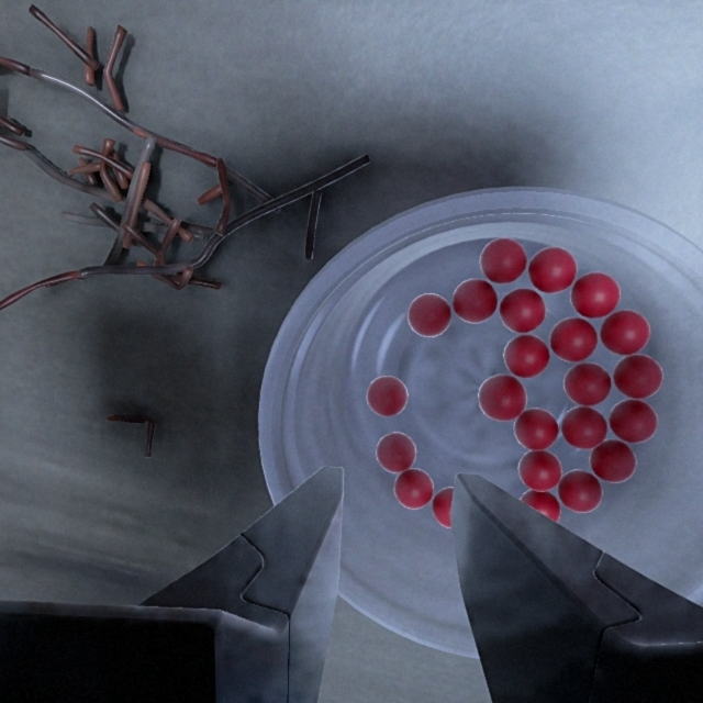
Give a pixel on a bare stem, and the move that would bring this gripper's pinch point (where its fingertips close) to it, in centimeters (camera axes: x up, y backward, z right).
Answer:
(109, 154), offset (8.7, -6.2, -8.1)

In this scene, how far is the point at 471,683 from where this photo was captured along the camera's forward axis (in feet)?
0.702

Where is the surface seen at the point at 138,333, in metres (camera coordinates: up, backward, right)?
(0.006, -0.198, -0.074)

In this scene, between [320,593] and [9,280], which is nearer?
[320,593]

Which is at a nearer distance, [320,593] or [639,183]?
[320,593]

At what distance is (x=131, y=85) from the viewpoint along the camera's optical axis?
0.573ft

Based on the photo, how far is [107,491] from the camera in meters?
0.219

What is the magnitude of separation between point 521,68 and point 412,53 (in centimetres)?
3.0

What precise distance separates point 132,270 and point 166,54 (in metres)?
0.066

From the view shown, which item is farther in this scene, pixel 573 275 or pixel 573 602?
pixel 573 275

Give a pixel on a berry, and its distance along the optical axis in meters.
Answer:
(390, 401), 0.171 meters

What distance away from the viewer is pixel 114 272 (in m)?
0.170

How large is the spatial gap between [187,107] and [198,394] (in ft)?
0.309

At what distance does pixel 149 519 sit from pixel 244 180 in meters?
0.134

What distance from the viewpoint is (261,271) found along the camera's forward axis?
184mm

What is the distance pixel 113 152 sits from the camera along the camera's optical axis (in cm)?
17.3

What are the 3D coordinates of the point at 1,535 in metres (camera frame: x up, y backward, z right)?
(-0.076, -0.234, -0.145)

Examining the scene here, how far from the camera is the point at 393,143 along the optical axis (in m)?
0.166

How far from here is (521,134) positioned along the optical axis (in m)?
0.160
